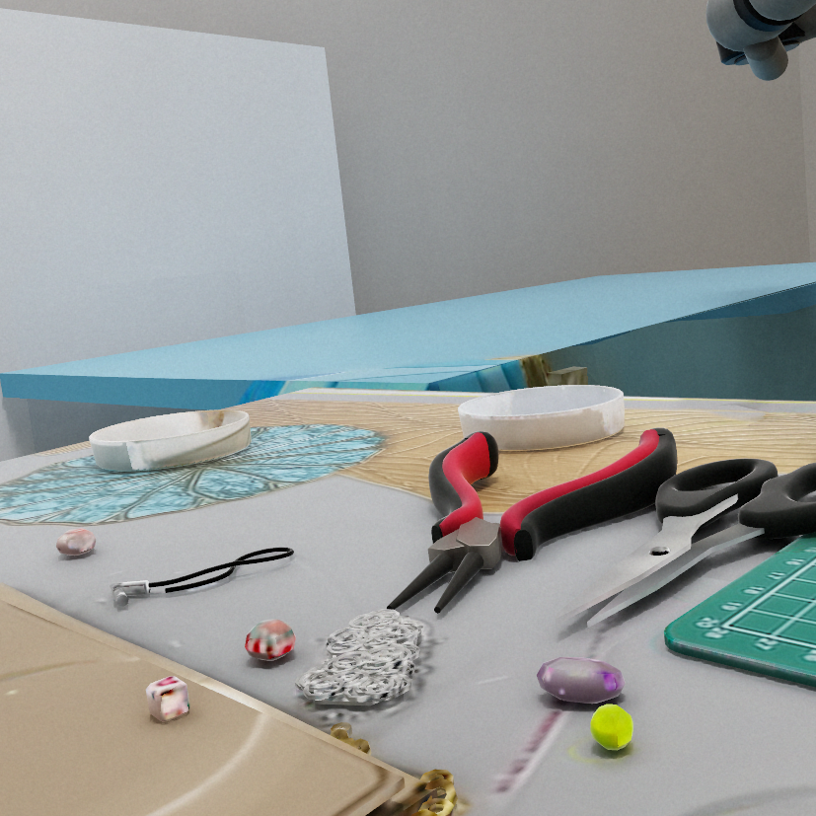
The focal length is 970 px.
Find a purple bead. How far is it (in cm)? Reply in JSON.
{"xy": [577, 675], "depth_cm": 16.9}
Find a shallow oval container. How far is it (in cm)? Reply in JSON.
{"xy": [234, 431], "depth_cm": 42.7}
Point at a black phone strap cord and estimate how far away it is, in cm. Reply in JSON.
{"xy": [127, 587], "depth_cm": 25.2}
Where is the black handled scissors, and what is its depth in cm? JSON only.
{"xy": [677, 500], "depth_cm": 26.2}
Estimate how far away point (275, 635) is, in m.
0.201
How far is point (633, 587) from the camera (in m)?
0.212
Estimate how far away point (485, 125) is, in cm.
168.9
